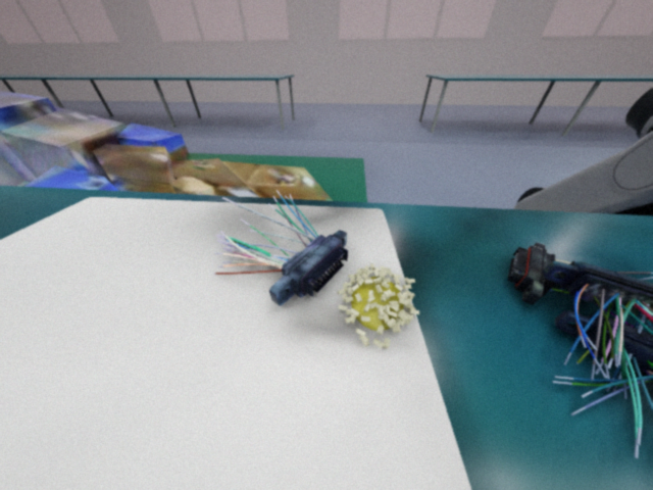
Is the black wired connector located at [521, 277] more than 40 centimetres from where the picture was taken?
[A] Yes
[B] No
B
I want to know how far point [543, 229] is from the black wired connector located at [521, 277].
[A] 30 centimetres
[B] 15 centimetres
B
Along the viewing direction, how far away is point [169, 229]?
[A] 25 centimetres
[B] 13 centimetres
A
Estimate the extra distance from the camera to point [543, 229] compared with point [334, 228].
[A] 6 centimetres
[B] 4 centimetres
A
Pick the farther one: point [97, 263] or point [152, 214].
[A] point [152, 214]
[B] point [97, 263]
A
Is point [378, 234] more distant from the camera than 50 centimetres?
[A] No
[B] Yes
A
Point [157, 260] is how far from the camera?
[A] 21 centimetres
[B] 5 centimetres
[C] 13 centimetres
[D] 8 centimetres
A
